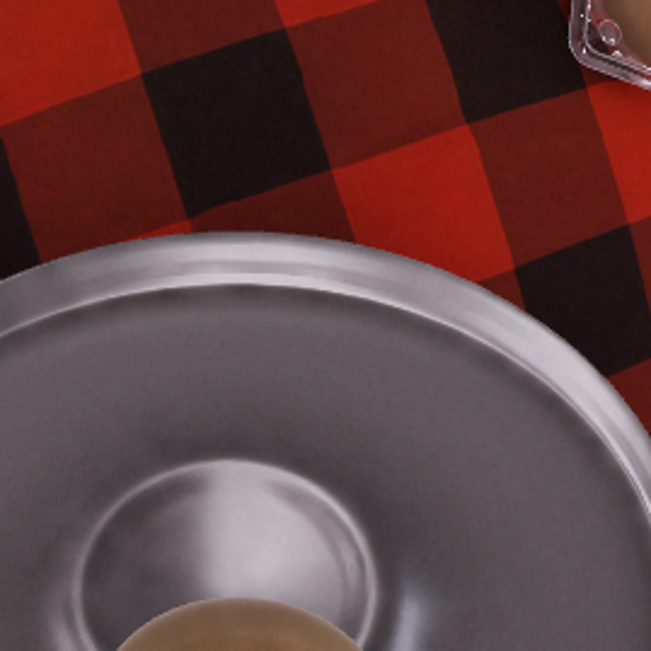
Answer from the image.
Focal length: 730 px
[INFO] the spot at pixel (x=27, y=105) depth: 17.5cm
[INFO] the spot at pixel (x=487, y=482) depth from viewpoint: 16.9cm
[INFO] camera range to the spot at pixel (x=470, y=473): 17.2cm
[INFO] depth order the spot at pixel (x=10, y=303) vs the spot at pixel (x=192, y=557) - farther: the spot at pixel (x=192, y=557)
